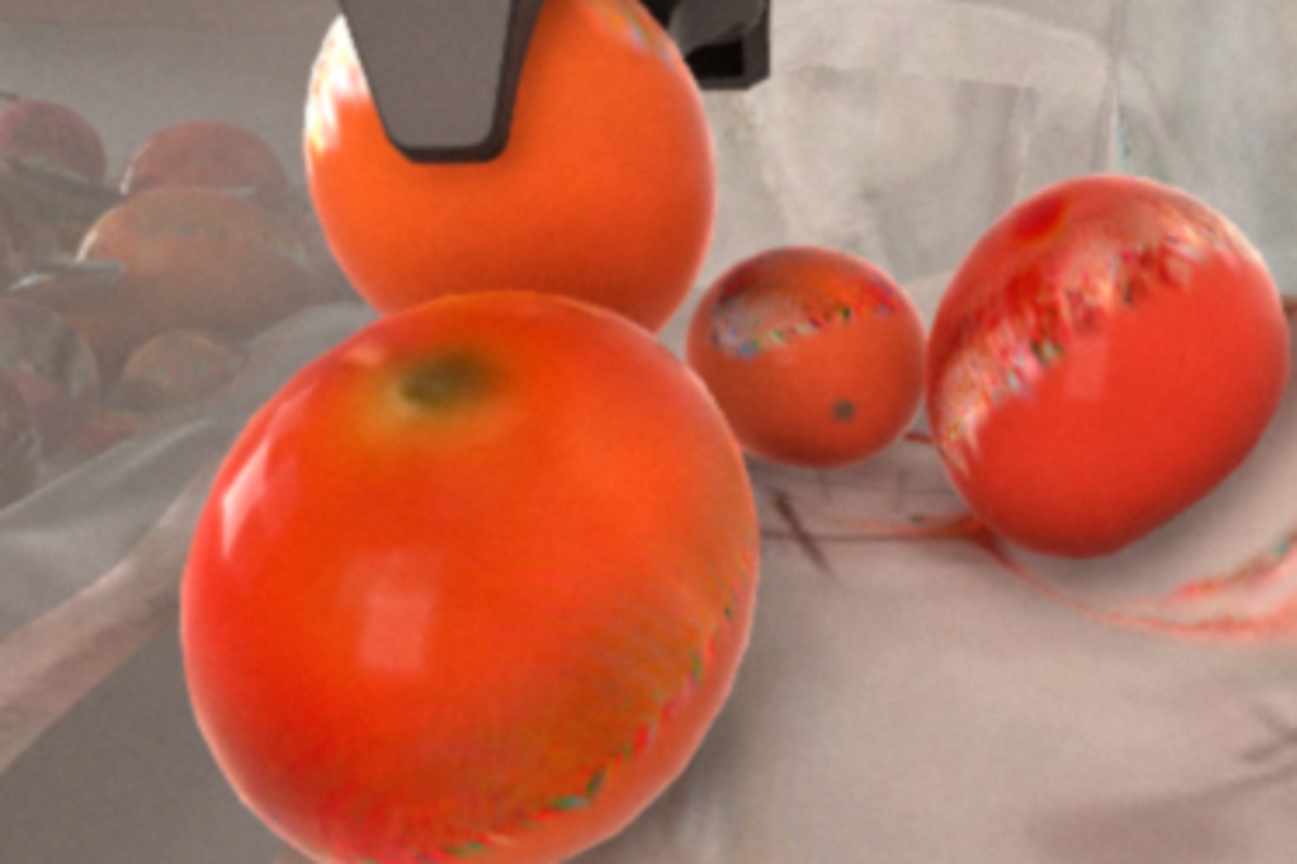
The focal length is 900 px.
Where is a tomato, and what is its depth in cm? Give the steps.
Position in the image: (1114, 400)
Opposite edges: (940, 464), (1258, 252)
Size in the image = sqrt((1258 - 940)**2 + (464 - 252)**2) = 382 px
Real size ~ 5.3 cm
Depth = focal length * real size / size in the image = 900 * 5.3 / 382 = 12.5 cm
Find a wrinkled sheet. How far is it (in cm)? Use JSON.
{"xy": [43, 678], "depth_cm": 6.9}
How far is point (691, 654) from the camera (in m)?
0.064
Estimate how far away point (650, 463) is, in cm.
6.6
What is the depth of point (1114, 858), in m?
0.075
